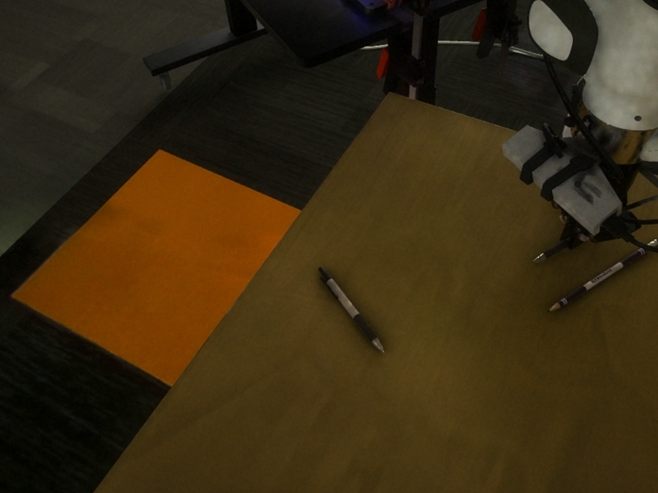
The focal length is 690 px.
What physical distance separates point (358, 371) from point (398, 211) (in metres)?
0.243

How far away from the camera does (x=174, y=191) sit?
6.485 feet

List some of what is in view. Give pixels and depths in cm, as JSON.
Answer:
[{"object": "pen", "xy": [346, 303], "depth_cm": 82.4}]

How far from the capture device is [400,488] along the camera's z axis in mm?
697

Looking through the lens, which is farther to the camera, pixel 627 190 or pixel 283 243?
pixel 283 243

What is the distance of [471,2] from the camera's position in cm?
112.6

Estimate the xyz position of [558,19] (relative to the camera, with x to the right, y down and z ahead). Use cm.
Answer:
(21.5, -21.3, 64.4)

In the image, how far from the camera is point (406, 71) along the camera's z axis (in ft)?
3.783

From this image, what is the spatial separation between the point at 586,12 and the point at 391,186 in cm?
38.0

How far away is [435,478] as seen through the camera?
2.304ft

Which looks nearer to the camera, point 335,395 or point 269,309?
point 335,395

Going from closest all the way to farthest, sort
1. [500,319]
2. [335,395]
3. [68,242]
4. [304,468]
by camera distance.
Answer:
[304,468] → [335,395] → [500,319] → [68,242]

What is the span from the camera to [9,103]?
2251mm

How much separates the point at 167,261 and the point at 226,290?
0.191 m

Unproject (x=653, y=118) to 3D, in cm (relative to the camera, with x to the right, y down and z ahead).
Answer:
(30.3, -12.0, 64.4)

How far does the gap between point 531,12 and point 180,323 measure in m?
1.241

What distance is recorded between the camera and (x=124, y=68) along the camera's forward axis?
2341mm

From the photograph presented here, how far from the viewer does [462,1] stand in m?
1.114
